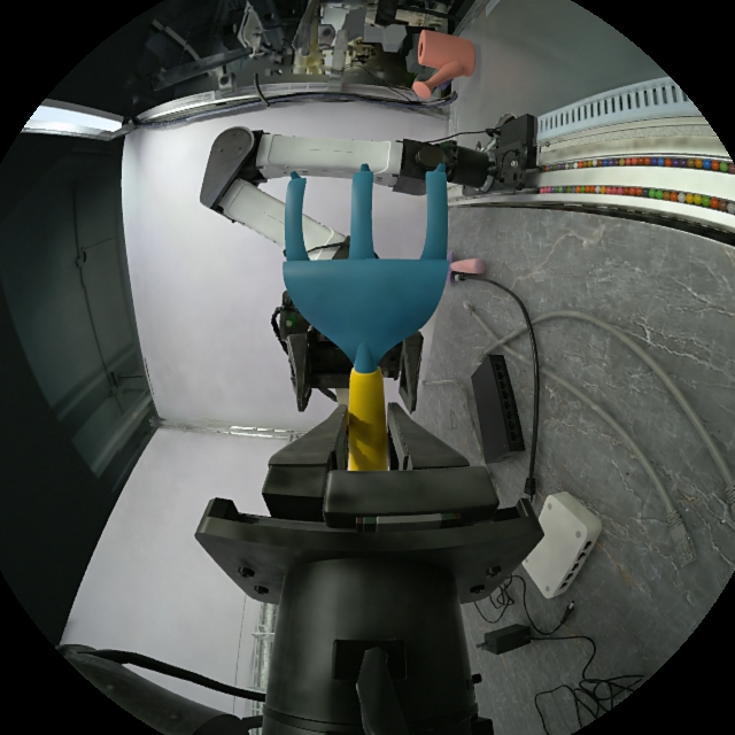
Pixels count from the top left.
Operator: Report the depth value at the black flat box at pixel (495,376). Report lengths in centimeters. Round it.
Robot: It's 36 centimeters away.
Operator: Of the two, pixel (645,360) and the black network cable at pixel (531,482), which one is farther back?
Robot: The black network cable at pixel (531,482) is further away.
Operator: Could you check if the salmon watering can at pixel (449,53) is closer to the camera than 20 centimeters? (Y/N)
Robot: N
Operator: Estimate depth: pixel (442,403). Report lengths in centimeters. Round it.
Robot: 64 centimeters or so.
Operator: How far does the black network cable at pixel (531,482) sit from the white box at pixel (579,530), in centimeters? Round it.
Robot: Somewhere around 10 centimeters.
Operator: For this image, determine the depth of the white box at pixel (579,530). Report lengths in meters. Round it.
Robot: It's about 0.18 meters away.
